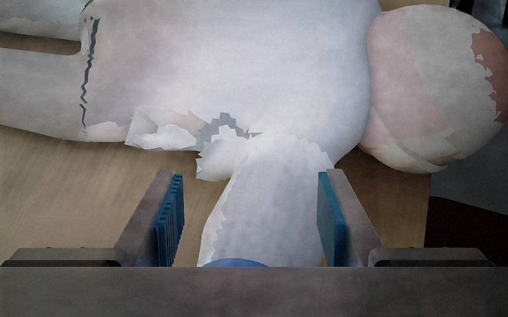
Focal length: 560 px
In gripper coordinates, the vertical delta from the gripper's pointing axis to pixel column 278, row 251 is 0.055 m down.
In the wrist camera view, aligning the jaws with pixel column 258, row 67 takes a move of 0.004 m to the right and 0.026 m up.
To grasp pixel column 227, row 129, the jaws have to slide left.
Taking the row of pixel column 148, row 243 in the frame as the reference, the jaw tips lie above it.
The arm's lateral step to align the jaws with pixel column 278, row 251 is 0.014 m to the right.
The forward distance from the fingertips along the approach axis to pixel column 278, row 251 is 0.064 m.
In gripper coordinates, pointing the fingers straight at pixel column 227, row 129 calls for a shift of 0.015 m to the left and 0.011 m down.
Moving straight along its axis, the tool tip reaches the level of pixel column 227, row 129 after 0.145 m.
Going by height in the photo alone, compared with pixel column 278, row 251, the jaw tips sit higher.
